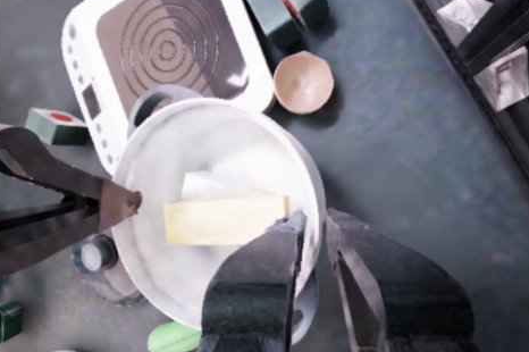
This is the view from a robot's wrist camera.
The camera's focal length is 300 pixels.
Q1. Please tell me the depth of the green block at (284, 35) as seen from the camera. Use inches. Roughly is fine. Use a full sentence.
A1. The depth of the green block at (284, 35) is 9 in.

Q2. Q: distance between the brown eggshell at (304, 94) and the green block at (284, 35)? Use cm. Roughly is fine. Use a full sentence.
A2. The 3D distance between the brown eggshell at (304, 94) and the green block at (284, 35) comes to 5 cm.

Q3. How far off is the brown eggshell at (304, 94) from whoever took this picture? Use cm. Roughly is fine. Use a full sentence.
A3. The distance from the camera to the brown eggshell at (304, 94) is 24 cm.

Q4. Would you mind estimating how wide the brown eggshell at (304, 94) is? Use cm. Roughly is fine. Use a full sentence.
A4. The true width of the brown eggshell at (304, 94) is 4 cm.

